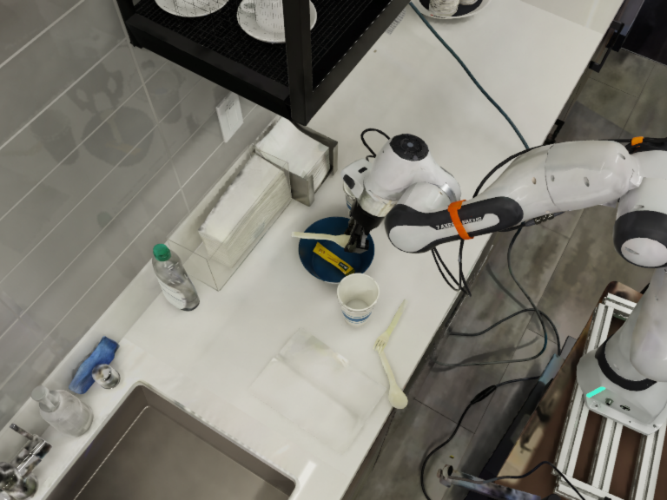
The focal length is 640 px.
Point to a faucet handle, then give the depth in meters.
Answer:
[43,446], 1.234 meters

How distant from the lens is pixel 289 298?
58.07 inches

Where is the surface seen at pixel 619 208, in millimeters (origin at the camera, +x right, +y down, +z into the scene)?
(440, -63, 956)

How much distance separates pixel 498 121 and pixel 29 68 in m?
1.23

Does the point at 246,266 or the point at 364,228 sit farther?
the point at 246,266

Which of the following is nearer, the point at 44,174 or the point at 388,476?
the point at 44,174

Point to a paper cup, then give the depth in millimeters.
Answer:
[353,297], 1437 millimeters

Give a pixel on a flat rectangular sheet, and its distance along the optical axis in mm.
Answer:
(301, 384), 1368 mm

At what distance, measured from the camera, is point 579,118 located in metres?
2.88

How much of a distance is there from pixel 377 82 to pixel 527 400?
44.86 inches

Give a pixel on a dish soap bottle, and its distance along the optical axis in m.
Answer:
[180, 285], 1.344 m

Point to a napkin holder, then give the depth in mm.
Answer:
(241, 246), 1477 mm

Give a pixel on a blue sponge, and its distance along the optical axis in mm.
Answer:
(82, 372), 1317 mm

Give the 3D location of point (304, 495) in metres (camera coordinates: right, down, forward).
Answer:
(-0.057, 0.485, 1.262)

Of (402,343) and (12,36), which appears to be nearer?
(12,36)

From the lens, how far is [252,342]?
1.42 m

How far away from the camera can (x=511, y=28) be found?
192.8cm

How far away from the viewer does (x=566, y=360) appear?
1.53 m

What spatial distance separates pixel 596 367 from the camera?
1.39 m

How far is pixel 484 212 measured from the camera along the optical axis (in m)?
1.02

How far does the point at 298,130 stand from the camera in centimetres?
159.8

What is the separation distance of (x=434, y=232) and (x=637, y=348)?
1.426ft

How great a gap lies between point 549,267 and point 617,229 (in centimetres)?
162.1
